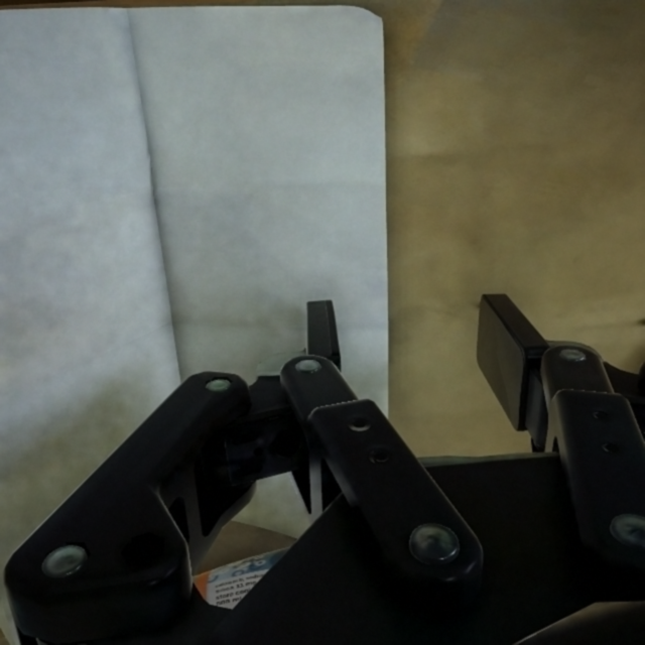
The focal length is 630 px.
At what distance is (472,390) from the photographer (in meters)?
0.224

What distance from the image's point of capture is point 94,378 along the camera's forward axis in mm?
180

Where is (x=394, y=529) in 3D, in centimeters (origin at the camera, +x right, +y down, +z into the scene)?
(0.9, 2.7, 8.0)

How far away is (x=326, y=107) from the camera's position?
168 millimetres

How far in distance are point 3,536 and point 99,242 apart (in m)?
0.083

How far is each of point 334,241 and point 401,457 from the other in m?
0.096

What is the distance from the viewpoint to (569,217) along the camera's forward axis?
0.652ft

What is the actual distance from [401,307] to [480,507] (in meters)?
0.120

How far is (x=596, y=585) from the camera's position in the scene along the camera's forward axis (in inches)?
3.09

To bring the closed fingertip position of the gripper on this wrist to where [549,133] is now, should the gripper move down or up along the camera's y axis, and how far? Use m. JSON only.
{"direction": "up", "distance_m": 0.058}

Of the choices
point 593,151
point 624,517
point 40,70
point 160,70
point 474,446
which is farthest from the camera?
point 474,446

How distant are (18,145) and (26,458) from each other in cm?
8.1

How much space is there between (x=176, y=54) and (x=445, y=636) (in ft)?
0.497

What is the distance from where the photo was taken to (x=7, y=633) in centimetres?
18.3

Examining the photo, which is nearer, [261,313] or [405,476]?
[405,476]

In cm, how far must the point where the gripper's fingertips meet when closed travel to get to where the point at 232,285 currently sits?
5.3

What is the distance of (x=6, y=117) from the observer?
14.3 centimetres

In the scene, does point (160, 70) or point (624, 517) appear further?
point (160, 70)

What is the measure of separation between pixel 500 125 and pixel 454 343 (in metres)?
0.072

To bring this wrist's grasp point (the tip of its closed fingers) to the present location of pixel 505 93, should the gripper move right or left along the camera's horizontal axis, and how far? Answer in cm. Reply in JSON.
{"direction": "right", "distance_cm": 3.0}

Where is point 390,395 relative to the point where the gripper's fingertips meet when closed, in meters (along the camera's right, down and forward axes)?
(0.001, 0.025, 0.045)

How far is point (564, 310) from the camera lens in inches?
8.38

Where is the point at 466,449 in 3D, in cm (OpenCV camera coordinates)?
(5.4, 4.8, 23.5)

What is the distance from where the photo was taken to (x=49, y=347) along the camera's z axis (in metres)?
0.167

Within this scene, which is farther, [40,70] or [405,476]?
[40,70]

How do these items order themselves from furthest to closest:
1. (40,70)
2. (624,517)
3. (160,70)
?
(160,70)
(40,70)
(624,517)

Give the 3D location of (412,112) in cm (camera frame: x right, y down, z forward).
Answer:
(2.6, -6.1, 18.2)
